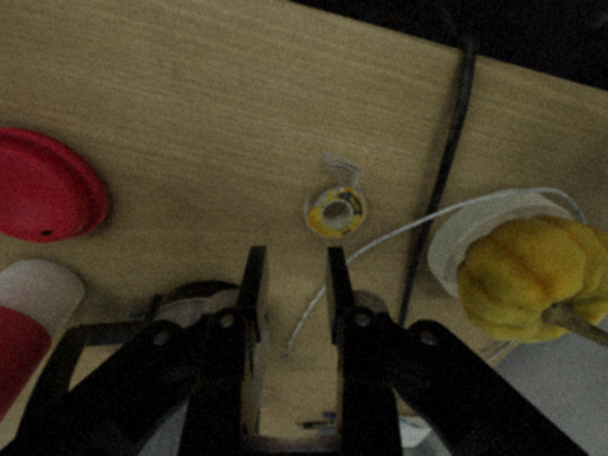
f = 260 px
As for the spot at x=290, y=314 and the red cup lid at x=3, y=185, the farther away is the spot at x=290, y=314.
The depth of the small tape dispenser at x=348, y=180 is 216 mm.
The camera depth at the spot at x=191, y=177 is 224 mm.
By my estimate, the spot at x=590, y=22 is 866 mm from the camera.
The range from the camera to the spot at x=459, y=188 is 252 mm.
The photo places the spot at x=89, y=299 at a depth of 293 mm.
